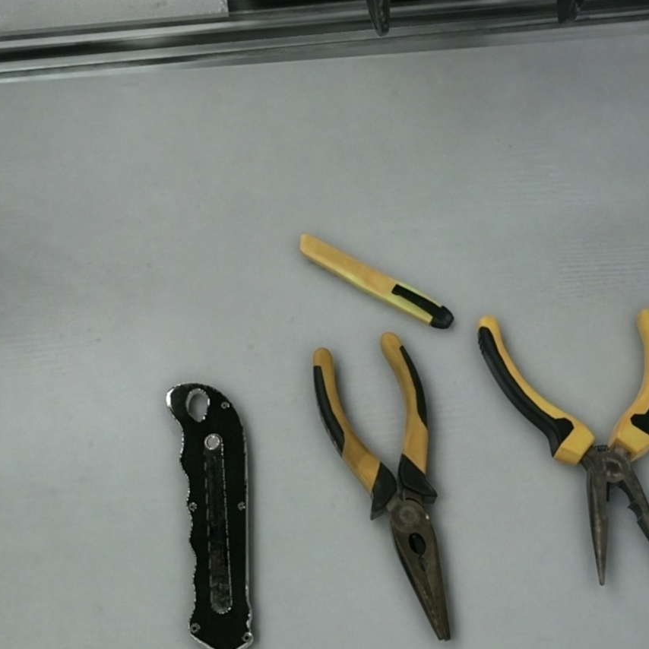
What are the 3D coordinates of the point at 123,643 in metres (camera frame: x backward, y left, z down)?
(-0.380, 0.094, 0.149)

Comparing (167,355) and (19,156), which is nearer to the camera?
(167,355)

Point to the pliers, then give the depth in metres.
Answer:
[624,445], 0.415 metres

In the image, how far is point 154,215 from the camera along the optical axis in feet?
1.67

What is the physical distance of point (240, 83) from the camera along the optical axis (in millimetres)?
568

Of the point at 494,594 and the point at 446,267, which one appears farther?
the point at 446,267

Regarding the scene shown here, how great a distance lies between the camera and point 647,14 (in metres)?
0.63

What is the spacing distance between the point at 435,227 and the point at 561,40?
221 mm

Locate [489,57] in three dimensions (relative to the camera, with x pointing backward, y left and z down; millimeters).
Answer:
(-582, -119, -193)

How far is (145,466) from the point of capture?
42.4 cm

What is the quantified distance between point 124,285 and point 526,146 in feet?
0.91

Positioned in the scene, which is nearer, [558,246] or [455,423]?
[455,423]

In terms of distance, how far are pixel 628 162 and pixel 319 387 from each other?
266mm

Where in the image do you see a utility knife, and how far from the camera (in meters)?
(222, 519), 0.404 meters

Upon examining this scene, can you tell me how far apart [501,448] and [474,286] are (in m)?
0.10

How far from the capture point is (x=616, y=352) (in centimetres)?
46.0

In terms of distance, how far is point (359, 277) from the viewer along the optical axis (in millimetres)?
475

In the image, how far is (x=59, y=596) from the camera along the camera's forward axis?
391 mm

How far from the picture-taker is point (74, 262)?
0.49 m
